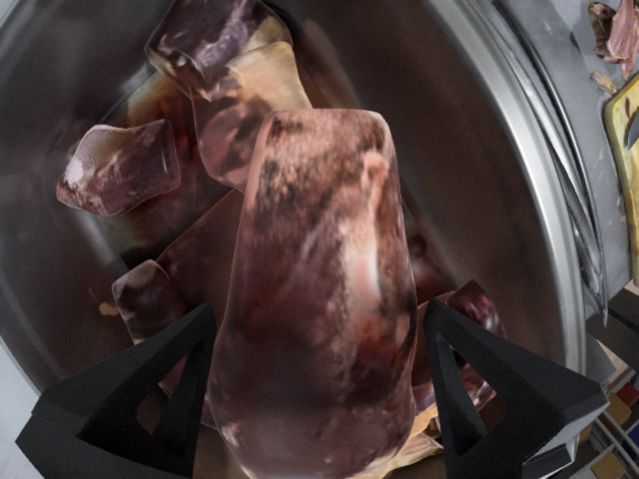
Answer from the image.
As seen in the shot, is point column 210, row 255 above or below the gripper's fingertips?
Point column 210, row 255 appears above the gripper's fingertips in the shot.
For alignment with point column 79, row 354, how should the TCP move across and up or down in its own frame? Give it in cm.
Go 18.8 centimetres left and 7.4 centimetres down.
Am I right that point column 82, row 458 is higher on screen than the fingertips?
No.
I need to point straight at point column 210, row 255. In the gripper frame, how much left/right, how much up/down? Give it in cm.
Shift 8.0 centimetres left and 2.7 centimetres down.
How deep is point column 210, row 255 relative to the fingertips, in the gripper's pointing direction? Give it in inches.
Roughly 3.3 inches.
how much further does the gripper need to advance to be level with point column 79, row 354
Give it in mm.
Roughly 9 millimetres ahead of the tips.
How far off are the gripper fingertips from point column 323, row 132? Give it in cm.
7.1 centimetres away.
